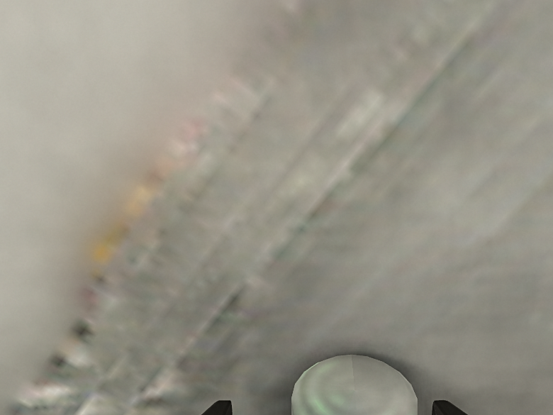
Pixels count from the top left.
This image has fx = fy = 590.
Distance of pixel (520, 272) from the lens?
11.3 cm
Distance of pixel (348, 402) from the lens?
11.1 cm
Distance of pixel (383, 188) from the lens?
10.7 cm
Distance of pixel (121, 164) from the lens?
10.8 cm
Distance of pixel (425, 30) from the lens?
9.4 cm
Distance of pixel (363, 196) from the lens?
10.8 cm
